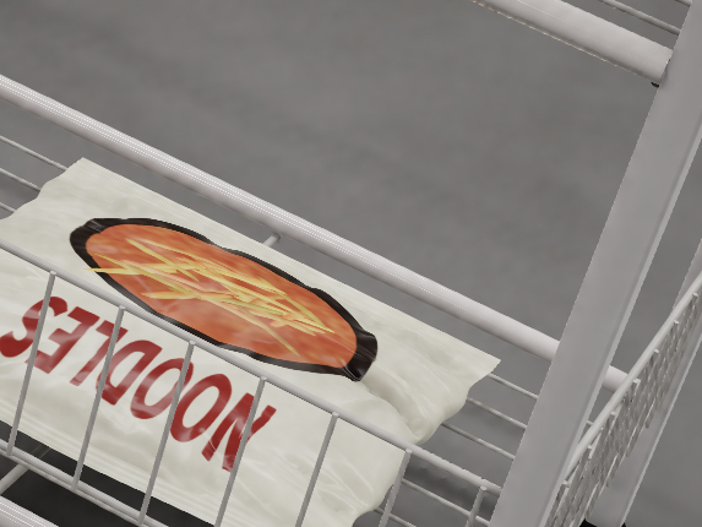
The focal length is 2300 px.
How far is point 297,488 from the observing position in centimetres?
81.5

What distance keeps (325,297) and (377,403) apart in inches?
2.74

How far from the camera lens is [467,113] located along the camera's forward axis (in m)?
1.316

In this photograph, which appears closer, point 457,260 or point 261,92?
point 457,260

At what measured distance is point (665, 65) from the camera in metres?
0.627

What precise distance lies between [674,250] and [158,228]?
41.0cm

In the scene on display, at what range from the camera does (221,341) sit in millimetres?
861

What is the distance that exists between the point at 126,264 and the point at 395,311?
0.120 metres

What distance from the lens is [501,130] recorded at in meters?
1.310

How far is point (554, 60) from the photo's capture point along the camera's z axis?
4.627 ft

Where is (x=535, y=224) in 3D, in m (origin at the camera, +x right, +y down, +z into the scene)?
(0.099, -0.021, 1.226)

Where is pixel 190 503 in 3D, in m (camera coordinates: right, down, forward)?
(-0.056, 0.084, 0.800)

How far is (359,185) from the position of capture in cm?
120.9

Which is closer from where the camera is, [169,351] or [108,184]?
[169,351]

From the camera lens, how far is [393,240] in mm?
1170

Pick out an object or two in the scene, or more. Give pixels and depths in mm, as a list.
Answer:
- white wire rack [565, 398]: 682 mm

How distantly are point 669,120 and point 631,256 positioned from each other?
0.143ft

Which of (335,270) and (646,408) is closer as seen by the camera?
(646,408)
